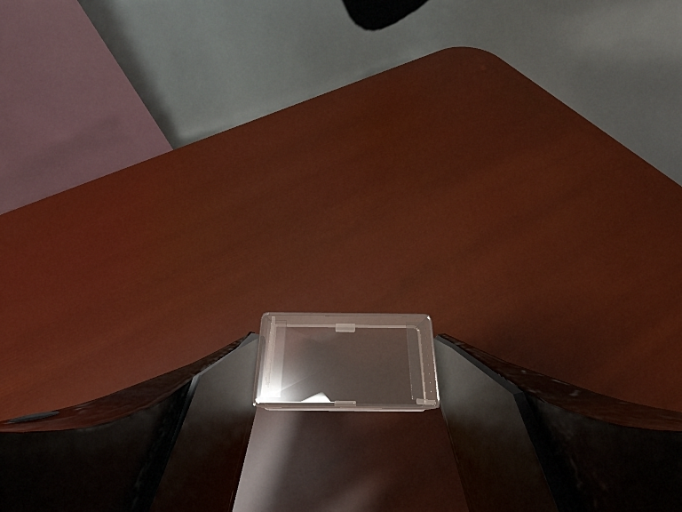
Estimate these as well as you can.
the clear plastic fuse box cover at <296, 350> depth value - 4.5 inches
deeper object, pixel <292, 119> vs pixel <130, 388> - pixel <292, 119>
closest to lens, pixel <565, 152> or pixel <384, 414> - pixel <384, 414>
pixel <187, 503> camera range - 2.6 inches
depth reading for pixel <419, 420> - 6.0 inches
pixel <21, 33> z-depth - 6.1 inches
